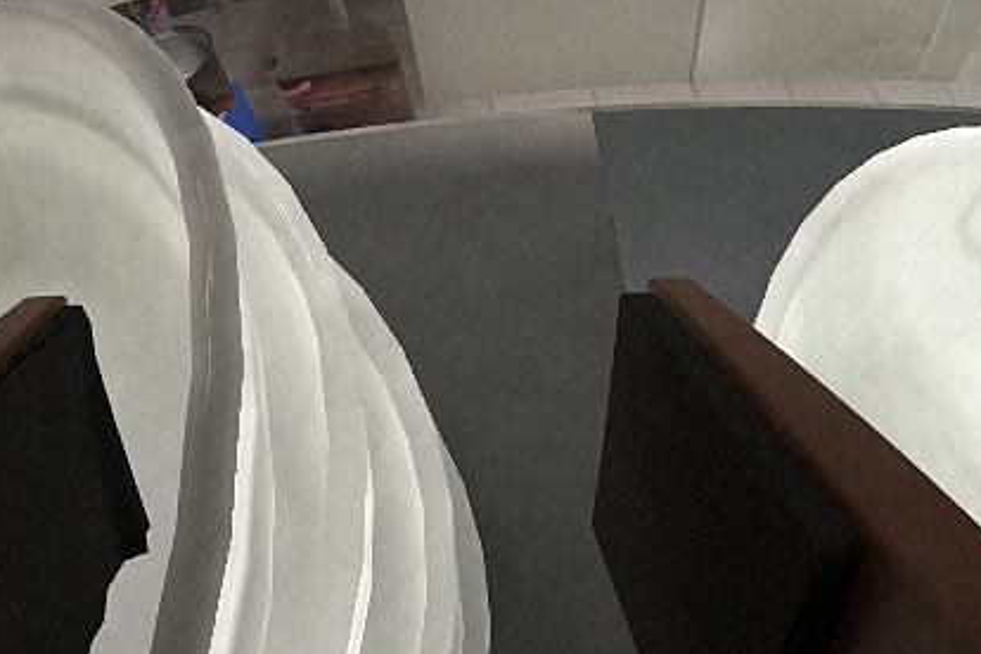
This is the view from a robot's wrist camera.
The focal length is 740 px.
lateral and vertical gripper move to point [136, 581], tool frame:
Left: 39 mm, down: 46 mm.
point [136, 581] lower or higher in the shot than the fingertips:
Lower.
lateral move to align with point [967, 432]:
Right: 158 mm.
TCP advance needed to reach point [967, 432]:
75 mm.
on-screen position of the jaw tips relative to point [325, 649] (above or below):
Above.
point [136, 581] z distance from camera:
113 mm.
